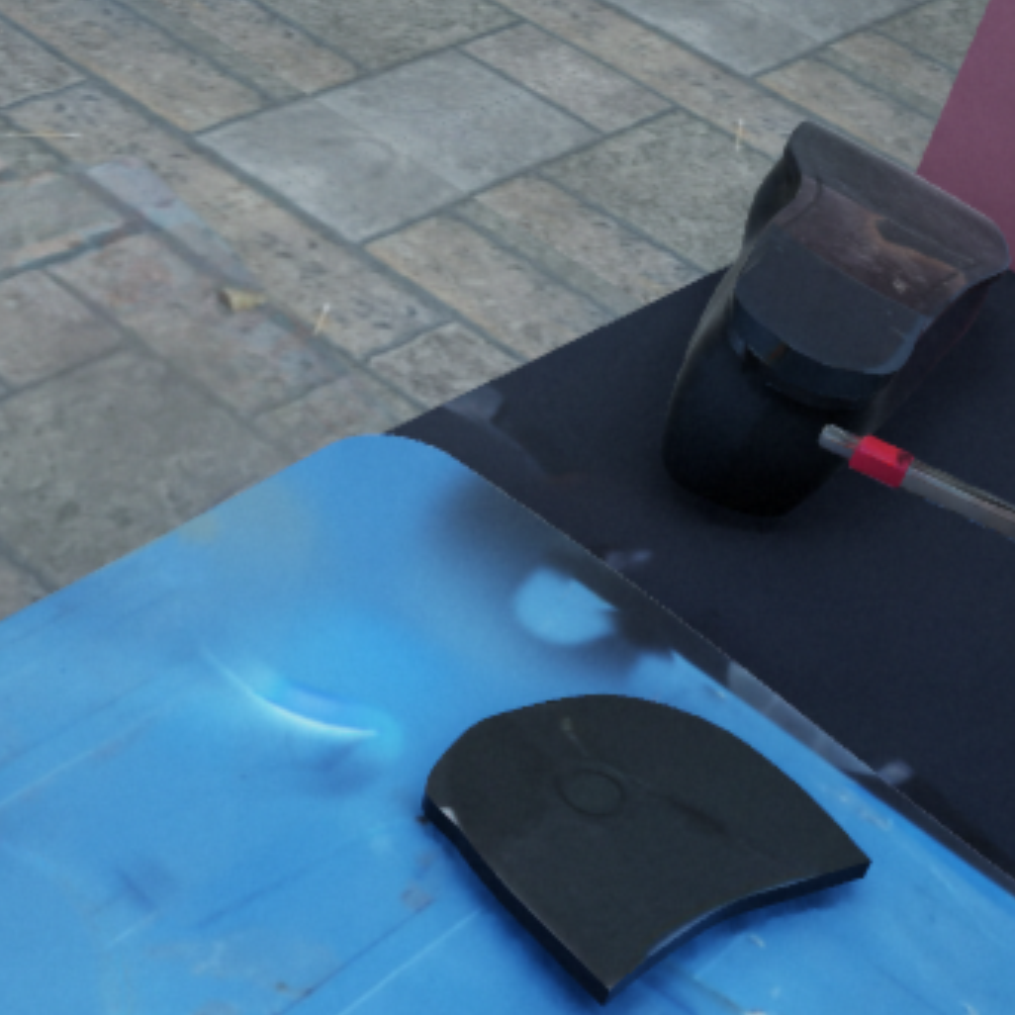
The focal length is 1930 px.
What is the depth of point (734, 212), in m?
1.779
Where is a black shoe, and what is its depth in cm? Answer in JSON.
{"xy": [879, 271], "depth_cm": 72.9}
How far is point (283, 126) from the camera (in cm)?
175.0
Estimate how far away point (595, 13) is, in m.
2.038
